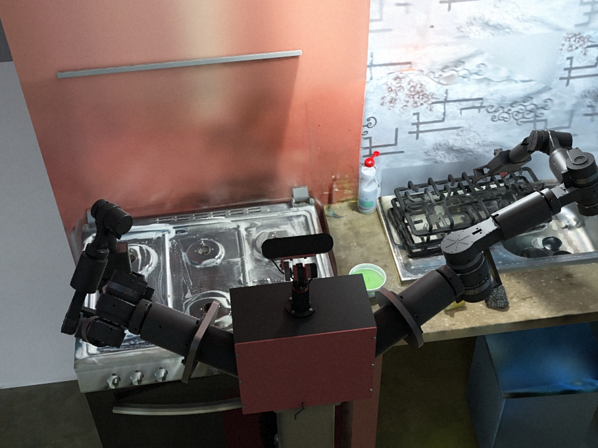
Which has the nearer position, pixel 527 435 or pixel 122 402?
pixel 122 402

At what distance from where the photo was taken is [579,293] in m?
2.508

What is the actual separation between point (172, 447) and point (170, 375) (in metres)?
0.391

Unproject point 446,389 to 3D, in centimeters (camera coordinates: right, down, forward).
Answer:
(60.6, 68.1, 327.3)

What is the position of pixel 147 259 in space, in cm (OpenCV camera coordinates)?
(-48.3, 11.3, 254.4)

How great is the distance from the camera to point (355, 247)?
105.48 inches

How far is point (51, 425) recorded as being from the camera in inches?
125.32

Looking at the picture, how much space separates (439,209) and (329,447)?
41.11 inches

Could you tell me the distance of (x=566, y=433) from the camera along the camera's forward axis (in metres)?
2.846

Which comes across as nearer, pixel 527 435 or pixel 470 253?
pixel 470 253

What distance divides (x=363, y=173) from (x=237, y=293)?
100.1 cm

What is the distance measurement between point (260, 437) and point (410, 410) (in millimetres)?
827

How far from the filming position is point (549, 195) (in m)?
1.864

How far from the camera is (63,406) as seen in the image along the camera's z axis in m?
3.251

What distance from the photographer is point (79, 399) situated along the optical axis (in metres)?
3.272

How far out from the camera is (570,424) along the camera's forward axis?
280.3 centimetres

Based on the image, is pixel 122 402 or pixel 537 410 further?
pixel 537 410
